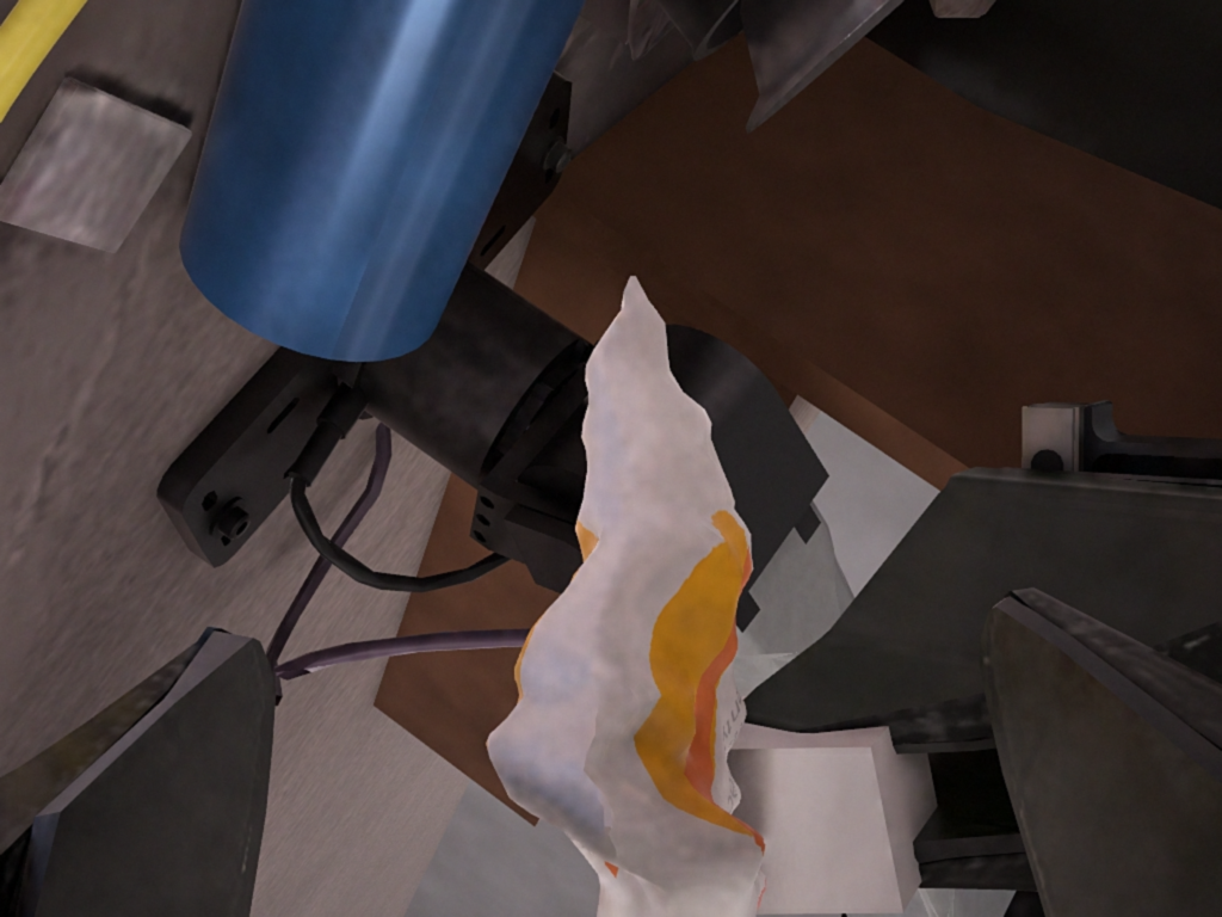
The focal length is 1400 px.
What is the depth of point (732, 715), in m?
0.162
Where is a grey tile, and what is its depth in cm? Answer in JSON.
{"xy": [66, 189], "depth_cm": 28.2}
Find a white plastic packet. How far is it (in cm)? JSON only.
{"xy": [658, 684], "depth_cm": 13.2}
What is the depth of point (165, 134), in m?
0.301
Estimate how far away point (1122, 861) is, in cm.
11.5
